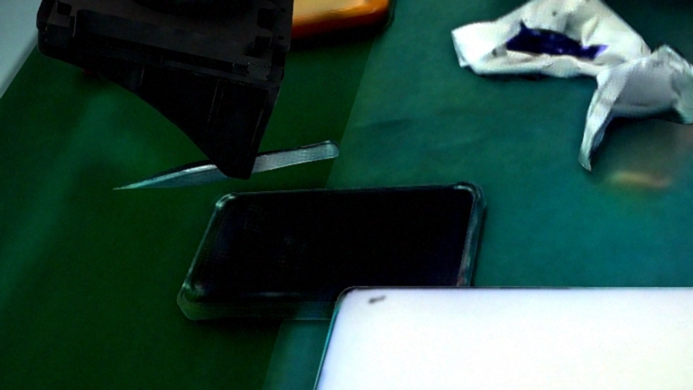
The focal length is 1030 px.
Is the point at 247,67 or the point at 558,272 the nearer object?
the point at 247,67

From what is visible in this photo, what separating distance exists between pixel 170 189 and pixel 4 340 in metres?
0.127

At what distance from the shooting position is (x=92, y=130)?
0.684 metres

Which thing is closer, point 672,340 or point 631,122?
point 672,340

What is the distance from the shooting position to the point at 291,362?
1.618ft

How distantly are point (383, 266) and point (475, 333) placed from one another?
0.233ft

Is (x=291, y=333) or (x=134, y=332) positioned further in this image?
(x=134, y=332)

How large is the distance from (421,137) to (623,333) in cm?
19.3

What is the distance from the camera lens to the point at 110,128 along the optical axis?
26.74 inches

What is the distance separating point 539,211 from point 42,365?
0.269 m

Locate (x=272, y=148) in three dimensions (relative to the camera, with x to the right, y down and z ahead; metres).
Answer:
(-0.044, -0.028, 0.613)

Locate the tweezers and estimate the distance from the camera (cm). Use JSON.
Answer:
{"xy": [173, 178], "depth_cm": 50.3}

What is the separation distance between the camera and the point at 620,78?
0.536 m

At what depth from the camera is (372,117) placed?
60.6cm

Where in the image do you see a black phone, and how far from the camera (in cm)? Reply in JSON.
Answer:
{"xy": [283, 256], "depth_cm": 52.7}

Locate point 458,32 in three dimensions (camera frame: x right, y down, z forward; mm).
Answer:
(68, -98, 627)

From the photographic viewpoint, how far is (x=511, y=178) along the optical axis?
53.6 cm

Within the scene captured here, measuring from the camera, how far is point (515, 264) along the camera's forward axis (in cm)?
49.5

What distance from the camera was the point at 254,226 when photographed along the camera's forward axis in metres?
0.550

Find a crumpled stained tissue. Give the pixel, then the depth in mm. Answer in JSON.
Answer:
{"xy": [504, 41], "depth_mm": 602}
